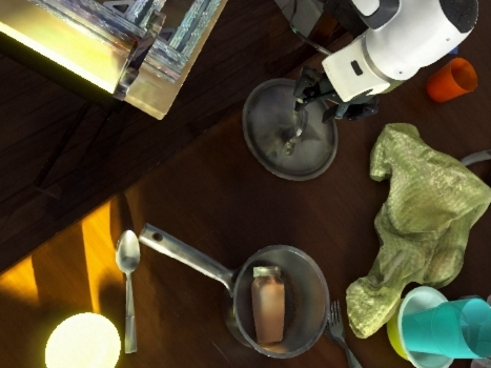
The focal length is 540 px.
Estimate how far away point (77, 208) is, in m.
1.460
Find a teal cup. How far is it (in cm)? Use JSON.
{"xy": [475, 325], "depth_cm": 87.4}
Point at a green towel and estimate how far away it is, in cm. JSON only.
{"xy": [436, 220], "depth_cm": 100.8}
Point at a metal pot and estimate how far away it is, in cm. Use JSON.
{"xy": [308, 278], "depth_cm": 83.1}
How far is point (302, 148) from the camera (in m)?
0.958
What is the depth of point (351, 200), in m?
0.984
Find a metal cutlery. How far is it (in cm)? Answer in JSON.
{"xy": [338, 329], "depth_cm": 87.7}
